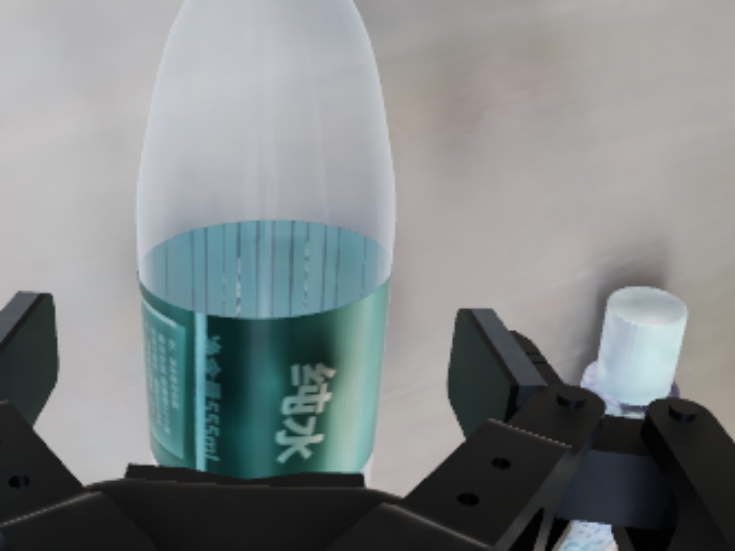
How far is the clear bottle seen at (307, 236) from where the picture was taken?
A: 15 centimetres
B: 10 centimetres
A
The spot at (442, 148) is less than 47 centimetres from camera, true?
A: No
B: Yes
B
How much distance separates the camera from the spot at (563, 479)?
A: 9 centimetres
B: 6 centimetres
A
